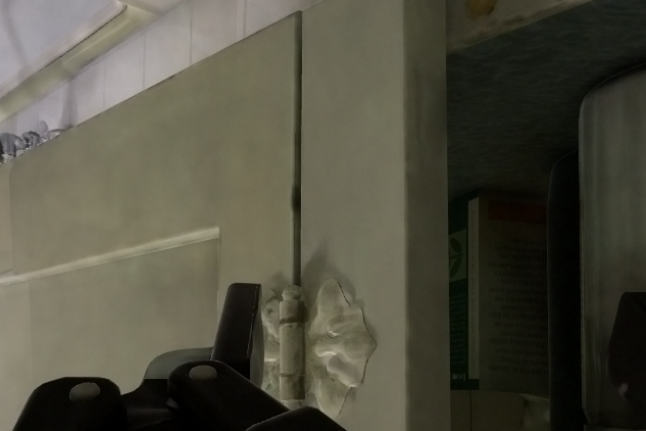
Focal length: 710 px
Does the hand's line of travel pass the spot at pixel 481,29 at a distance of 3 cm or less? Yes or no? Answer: No
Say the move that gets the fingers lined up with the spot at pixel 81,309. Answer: Slide 14 cm to the left and 8 cm down.
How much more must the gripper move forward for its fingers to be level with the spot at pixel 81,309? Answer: Roughly 17 cm.
